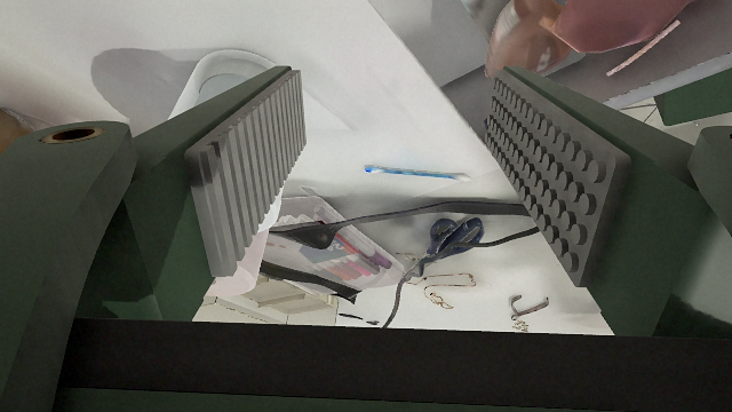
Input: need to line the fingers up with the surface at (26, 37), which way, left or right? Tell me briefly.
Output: Left for the surface at (26, 37).
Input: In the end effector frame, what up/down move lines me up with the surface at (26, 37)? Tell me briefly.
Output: Should be 0.6 cm up.
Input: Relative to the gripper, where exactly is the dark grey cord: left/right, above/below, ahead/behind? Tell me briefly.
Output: It's 1.6 cm right, 26.8 cm down and 24.3 cm forward.
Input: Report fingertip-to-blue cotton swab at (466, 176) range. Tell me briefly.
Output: Approximately 20.2 cm.
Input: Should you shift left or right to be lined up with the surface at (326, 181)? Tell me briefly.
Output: Left, that's it.
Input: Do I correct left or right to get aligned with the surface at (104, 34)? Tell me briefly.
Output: The answer is left.
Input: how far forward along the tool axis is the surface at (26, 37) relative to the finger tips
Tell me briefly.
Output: 13.4 cm more.
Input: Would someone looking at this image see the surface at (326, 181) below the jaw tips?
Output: Yes.
